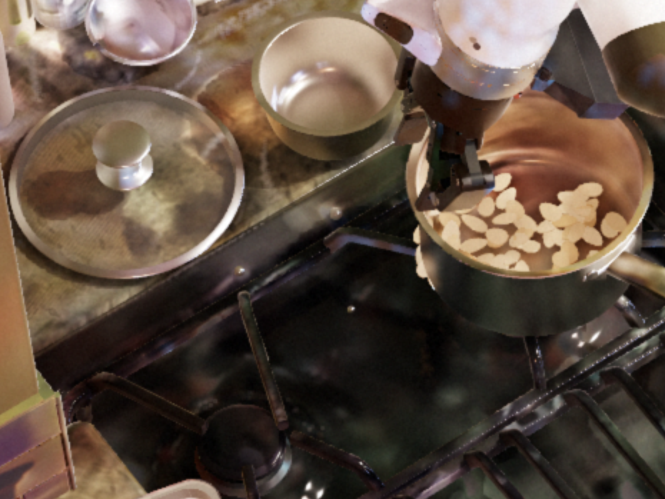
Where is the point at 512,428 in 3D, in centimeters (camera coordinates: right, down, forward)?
(13.6, 13.5, 376.4)

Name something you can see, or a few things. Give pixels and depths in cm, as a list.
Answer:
- deep round bowl (309, 102): 399.6 cm
- pot lid (178, 182): 392.9 cm

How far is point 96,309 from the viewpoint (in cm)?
389.5

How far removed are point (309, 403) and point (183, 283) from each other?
143 mm

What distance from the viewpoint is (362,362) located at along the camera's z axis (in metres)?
3.86

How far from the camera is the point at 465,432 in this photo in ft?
12.41

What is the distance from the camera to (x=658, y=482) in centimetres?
372.2

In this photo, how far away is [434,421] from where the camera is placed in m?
3.83

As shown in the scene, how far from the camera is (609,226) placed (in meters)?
3.84

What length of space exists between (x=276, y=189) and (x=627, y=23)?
0.57 meters

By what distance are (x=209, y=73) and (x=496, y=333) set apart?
343 millimetres

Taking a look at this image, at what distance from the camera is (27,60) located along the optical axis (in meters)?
4.03

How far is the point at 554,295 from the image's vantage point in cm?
374.5

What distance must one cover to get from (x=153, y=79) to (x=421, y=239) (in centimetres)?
32.7

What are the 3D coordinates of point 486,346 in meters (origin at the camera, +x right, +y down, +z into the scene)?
(0.119, 0.075, 3.861)
